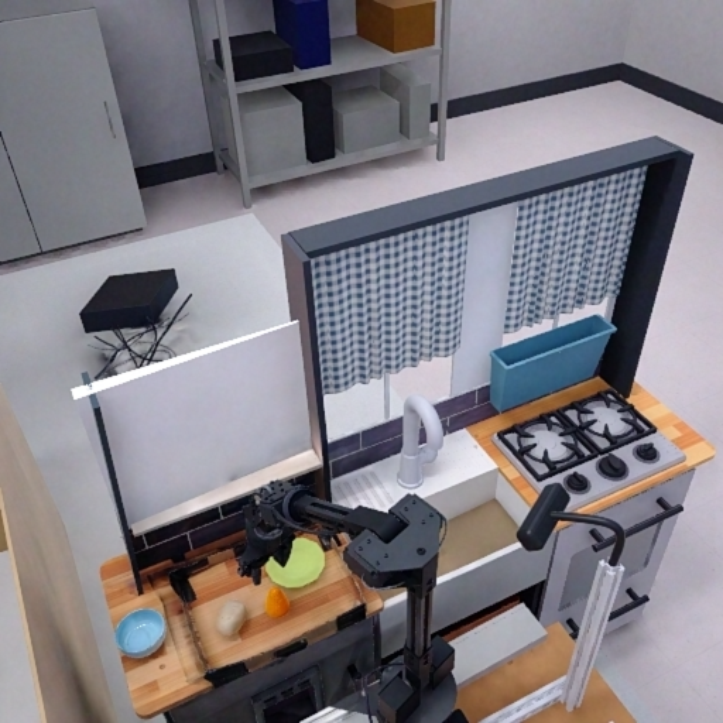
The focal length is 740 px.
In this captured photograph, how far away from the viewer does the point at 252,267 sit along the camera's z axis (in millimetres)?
2940

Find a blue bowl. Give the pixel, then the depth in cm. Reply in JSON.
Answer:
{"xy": [132, 636], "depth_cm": 113.1}

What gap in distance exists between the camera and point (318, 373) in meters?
1.091

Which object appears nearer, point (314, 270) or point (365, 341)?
point (314, 270)

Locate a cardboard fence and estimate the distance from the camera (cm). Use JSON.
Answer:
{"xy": [230, 674], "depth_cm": 107.6}

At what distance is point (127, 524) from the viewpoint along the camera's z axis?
1.126 meters

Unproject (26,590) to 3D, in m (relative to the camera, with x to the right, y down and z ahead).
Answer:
(-0.461, 0.315, 1.021)

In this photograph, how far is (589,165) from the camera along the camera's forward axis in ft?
3.798

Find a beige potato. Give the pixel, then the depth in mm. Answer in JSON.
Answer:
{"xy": [230, 619], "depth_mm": 1111}

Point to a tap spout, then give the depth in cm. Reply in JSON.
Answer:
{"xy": [434, 427], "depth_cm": 117.5}

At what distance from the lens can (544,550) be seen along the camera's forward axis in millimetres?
1299

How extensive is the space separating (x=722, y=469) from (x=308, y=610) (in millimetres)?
1404

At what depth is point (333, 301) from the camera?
1.112 metres

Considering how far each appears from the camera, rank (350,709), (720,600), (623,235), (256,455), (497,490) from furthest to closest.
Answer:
(720,600), (497,490), (623,235), (256,455), (350,709)

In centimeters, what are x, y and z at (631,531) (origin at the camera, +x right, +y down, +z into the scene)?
(48.2, 30.3, 132.5)

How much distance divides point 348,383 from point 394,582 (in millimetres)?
516

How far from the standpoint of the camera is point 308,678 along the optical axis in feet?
3.911

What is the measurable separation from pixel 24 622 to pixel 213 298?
1.922m

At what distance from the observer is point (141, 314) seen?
262.3 cm

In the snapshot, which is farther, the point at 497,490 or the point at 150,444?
the point at 497,490

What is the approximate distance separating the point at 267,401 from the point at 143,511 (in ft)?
0.826
